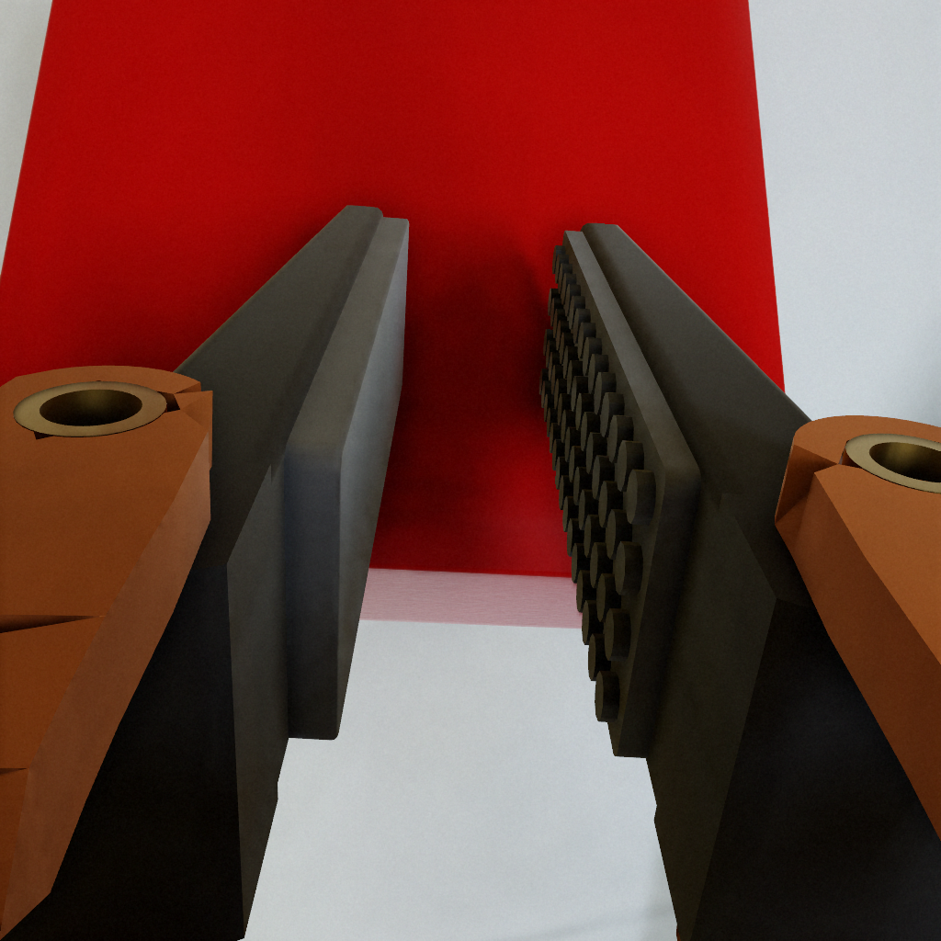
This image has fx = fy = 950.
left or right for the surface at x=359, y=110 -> Left
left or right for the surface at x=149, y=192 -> Left
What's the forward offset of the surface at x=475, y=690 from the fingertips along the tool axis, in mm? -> 109 mm
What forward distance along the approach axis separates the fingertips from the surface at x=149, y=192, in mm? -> 17 mm
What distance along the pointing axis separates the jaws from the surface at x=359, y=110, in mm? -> 30 mm
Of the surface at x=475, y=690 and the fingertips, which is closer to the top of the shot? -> The fingertips
